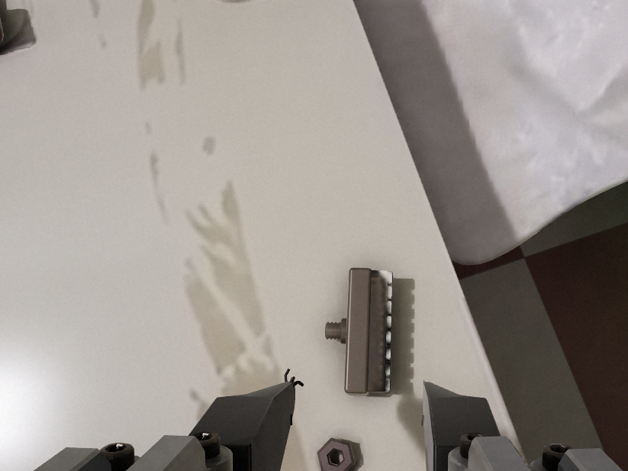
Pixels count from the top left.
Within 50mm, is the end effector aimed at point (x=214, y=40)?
No
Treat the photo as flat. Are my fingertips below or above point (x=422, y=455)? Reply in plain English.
The fingertips appear above point (x=422, y=455) in the photo.
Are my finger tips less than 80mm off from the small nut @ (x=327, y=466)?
Yes
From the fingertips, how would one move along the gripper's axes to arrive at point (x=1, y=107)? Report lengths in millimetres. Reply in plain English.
135mm left, 83mm up and 78mm forward to get there.
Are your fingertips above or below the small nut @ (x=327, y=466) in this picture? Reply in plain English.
The fingertips appear above the small nut @ (x=327, y=466) in the picture.
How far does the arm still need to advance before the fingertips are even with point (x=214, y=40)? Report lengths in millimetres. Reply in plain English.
Looks like 88mm.
